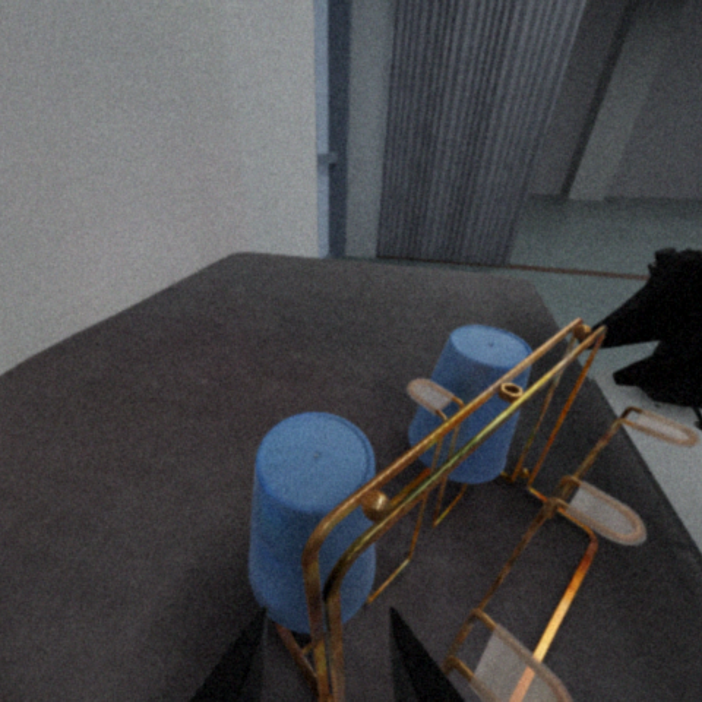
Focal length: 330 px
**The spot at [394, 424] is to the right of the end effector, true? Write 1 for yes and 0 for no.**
1

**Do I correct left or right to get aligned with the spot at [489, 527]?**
Right.

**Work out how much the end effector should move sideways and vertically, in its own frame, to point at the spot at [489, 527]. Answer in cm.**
13.5 centimetres to the right / 6.0 centimetres down.

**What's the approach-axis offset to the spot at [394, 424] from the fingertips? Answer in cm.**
26.0 centimetres.

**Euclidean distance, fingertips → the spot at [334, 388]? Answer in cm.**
31.8 centimetres.

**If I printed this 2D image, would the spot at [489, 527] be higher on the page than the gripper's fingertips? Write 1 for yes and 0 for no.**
1.

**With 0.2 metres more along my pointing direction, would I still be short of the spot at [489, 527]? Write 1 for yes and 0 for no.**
0

